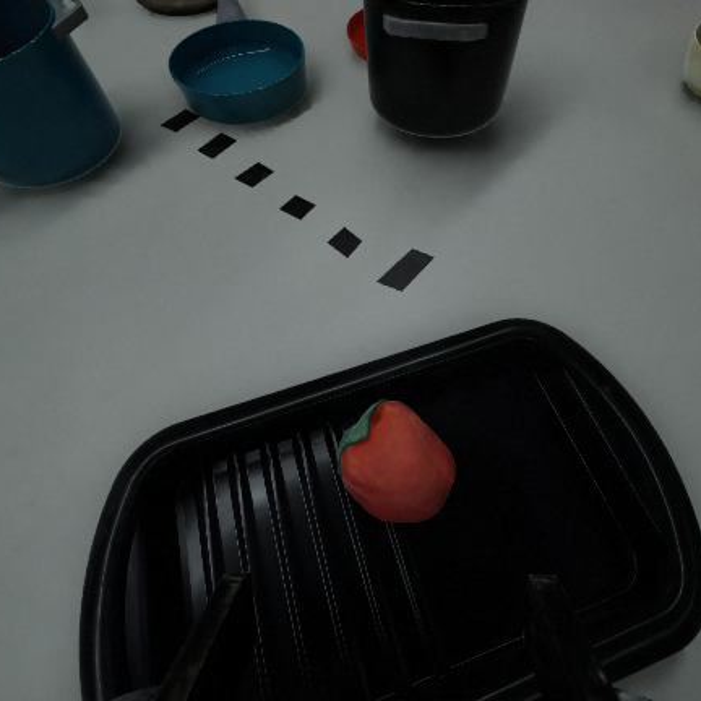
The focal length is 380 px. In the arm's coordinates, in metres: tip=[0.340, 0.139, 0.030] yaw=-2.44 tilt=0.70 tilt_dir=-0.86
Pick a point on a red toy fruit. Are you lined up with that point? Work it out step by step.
Red toy fruit: at (378, 447)
Going straight down, the gripper lands at: (391, 562)
Offset right in the image ≈ -0.004 m
Offset up in the image ≈ 0.044 m
Image right, in the arm's axes = (cos(yaw), sin(yaw)) = (cos(-2.44), sin(-2.44)) = (-0.764, -0.645)
Image up, in the arm's axes = (-sin(yaw), cos(yaw)) = (0.645, -0.764)
Move = offset right × image right + offset up × image up = -0.004 × (-0.764, -0.645) + 0.044 × (0.645, -0.764) = (0.031, -0.031) m
Target = tip + move = (0.340, 0.139) + (0.031, -0.031) = (0.371, 0.108) m
Distance to move = √(0.031² + (-0.031)²) = 0.044 m
Lined up (within 0.02 m)? 0.044 ≥ 0.02, so no
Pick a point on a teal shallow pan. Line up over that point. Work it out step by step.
Teal shallow pan: at (205, 64)
Going straight down, the gripper lands at: (391, 562)
Offset right in the image ≈ -0.174 m
Offset up in the image ≈ 0.403 m
Image right, in the arm's axes = (cos(yaw), sin(yaw)) = (cos(-2.44), sin(-2.44)) = (-0.764, -0.645)
Image up, in the arm's axes = (-sin(yaw), cos(yaw)) = (0.645, -0.764)
Move = offset right × image right + offset up × image up = -0.174 × (-0.764, -0.645) + 0.403 × (0.645, -0.764) = (0.393, -0.196) m
Target = tip + move = (0.340, 0.139) + (0.393, -0.196) = (0.733, -0.057) m
Distance to move = √(0.393² + (-0.196)²) = 0.439 m
Lined up already (within 0.02 m)? 0.439 ≥ 0.02, so no
